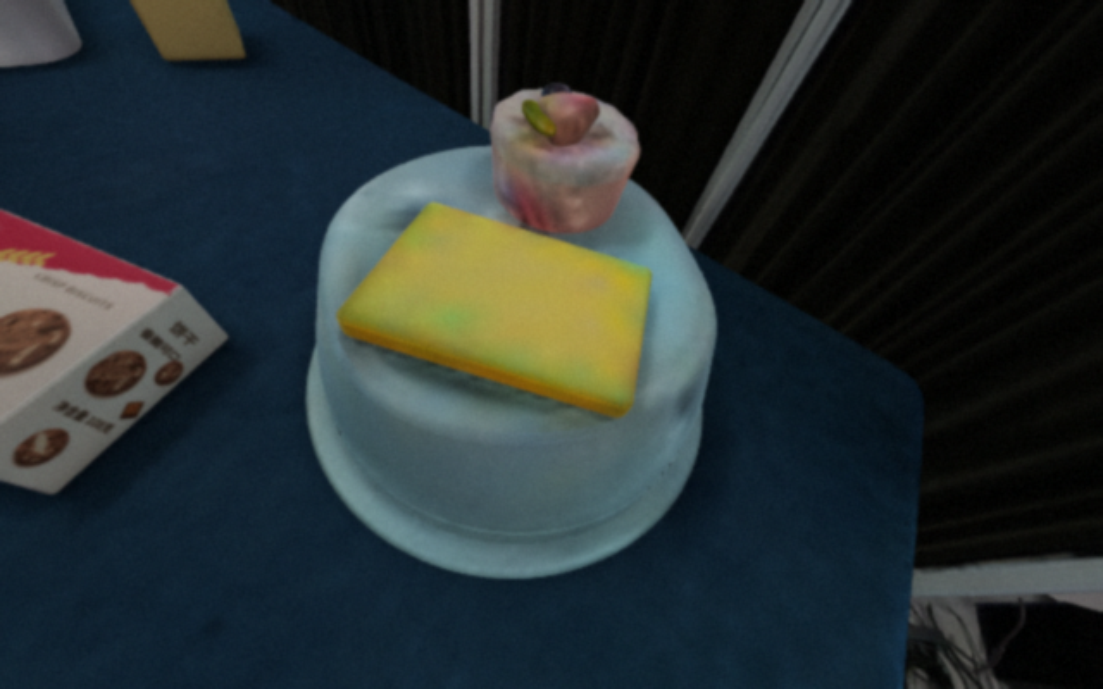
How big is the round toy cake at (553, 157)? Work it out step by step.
Physical size ≈ 6.4 cm
Opposite edges: (489, 129), (623, 189)
Size in the image = √((623 − 489)² + (189 − 129)²) = 147 px
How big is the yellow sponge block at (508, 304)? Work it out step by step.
Physical size ≈ 10.3 cm
Opposite edges: (376, 264), (642, 345)
Size in the image = √((642 − 376)² + (345 − 264)²) = 278 px
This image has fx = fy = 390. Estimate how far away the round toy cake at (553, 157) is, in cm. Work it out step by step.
Distance from the camera = focal length × physical size ÷ size in the image = 390 × 6.4 ÷ 147 = 17.0 cm
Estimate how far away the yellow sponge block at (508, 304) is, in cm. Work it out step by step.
Distance from the camera = focal length × physical size ÷ size in the image = 390 × 10.3 ÷ 278 = 14.4 cm
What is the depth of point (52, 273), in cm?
19.0
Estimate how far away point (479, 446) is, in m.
0.134
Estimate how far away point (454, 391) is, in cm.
13.4
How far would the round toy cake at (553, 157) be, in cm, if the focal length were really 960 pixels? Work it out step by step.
Distance from the camera = focal length × physical size ÷ size in the image = 960 × 6.4 ÷ 147 = 41.8 cm
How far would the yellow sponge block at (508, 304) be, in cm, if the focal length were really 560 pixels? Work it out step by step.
Distance from the camera = focal length × physical size ÷ size in the image = 560 × 10.3 ÷ 278 = 20.7 cm
